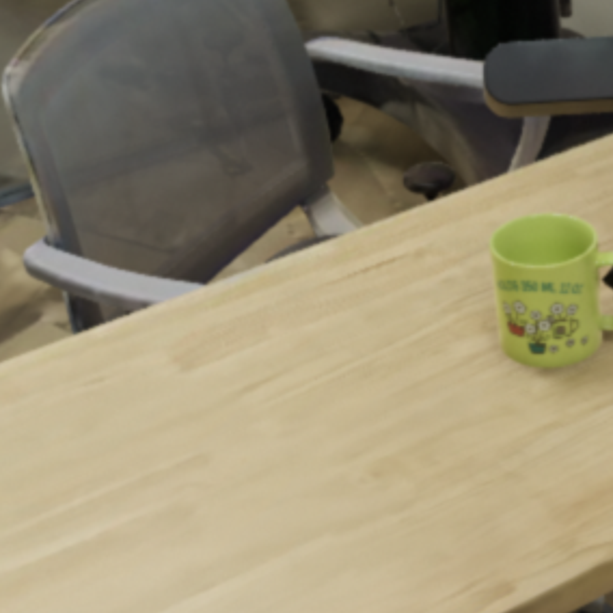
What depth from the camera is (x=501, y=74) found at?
0.719 metres

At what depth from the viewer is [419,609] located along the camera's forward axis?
1.039m

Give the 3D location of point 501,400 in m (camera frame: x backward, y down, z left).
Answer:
(-1.221, 0.073, -0.153)

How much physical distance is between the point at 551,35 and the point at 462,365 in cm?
156.2

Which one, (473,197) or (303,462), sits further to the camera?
(473,197)

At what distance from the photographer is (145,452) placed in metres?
1.231

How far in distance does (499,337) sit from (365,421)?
138 millimetres

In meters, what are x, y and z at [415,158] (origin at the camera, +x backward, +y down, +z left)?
(-3.103, -0.295, -0.217)

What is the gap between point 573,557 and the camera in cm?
105.9

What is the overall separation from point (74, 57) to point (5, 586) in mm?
723

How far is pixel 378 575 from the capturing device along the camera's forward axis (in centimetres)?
107.3

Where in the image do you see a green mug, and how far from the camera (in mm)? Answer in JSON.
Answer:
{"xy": [532, 292], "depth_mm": 1212}

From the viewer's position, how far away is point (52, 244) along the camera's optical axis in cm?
160.2

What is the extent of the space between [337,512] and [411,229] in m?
0.407

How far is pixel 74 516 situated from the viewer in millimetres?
1176

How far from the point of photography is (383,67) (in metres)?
1.897

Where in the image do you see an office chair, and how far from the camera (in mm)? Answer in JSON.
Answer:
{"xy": [197, 167], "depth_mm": 1846}
